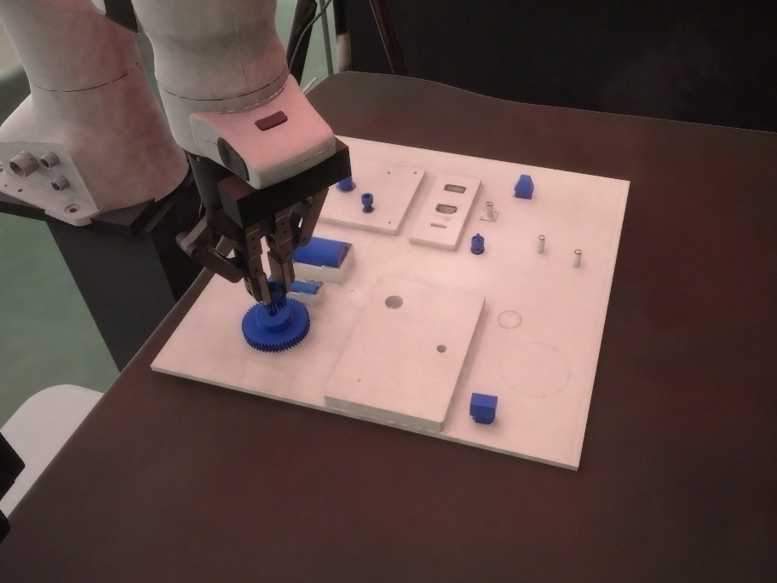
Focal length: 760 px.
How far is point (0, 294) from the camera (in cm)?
180.4
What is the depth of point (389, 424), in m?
0.639
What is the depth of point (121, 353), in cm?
102.4
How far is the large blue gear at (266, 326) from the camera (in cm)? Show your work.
Real size ≈ 6.1 cm
Endpoints: (242, 331), (310, 319)
Apparent size = √((310 − 242)² + (331 − 319)²) = 69 px
Distance from the camera = focal length × real size / apparent size = 760 × 6.1 / 69 = 67.2 cm
